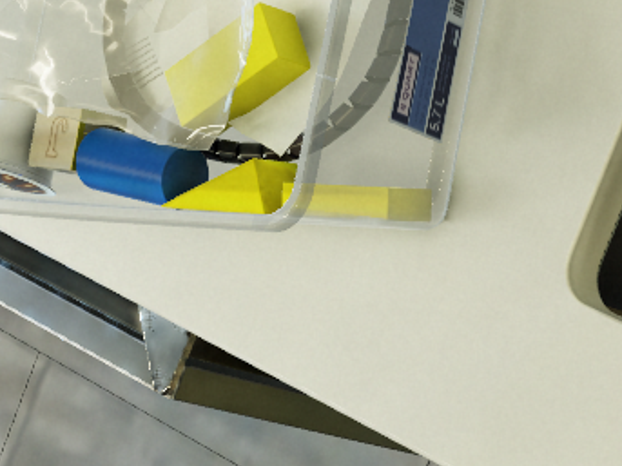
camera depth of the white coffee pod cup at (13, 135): 1.4 m
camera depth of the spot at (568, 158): 1.2 m
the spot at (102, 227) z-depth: 1.4 m
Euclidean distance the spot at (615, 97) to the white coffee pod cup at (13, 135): 0.3 m
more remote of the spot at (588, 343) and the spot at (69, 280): the spot at (69, 280)
